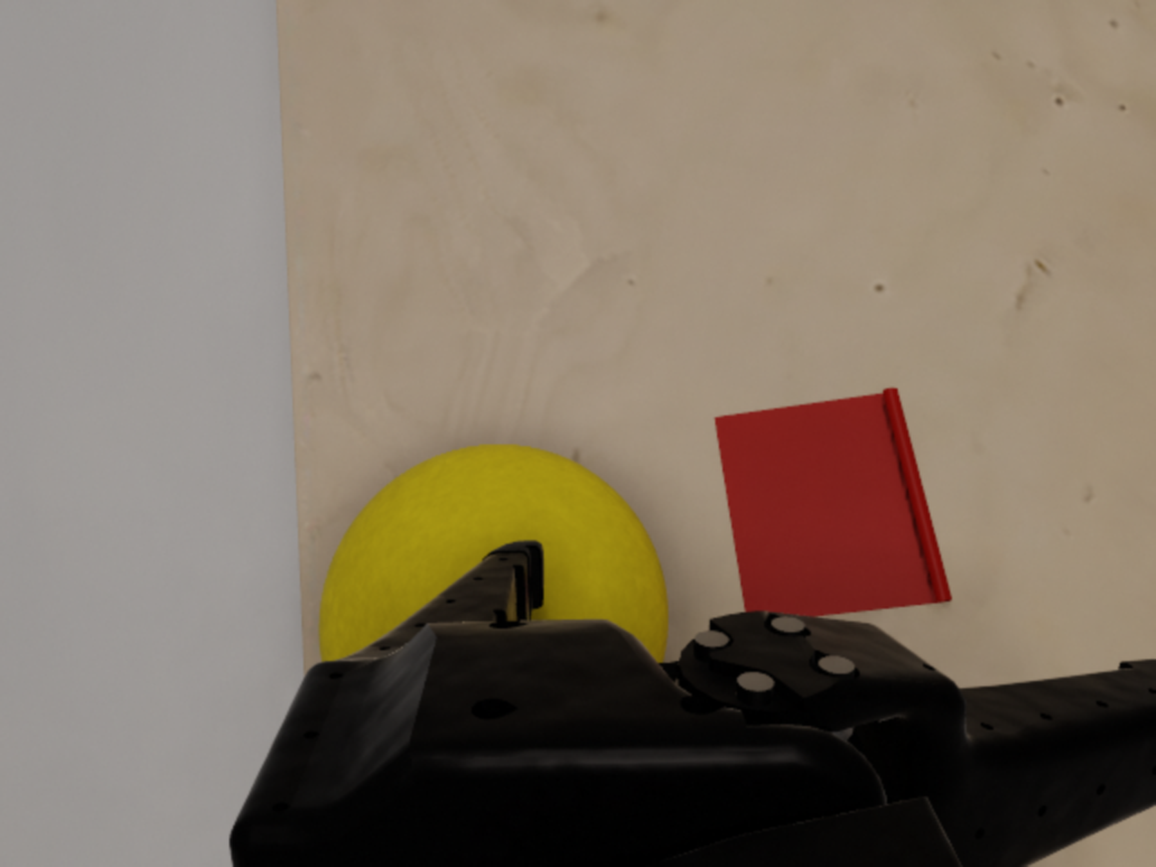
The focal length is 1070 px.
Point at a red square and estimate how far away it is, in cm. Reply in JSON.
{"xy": [801, 495], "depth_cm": 24.5}
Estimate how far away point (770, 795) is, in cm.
10.1
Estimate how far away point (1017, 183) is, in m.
0.259
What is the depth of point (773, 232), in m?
0.264
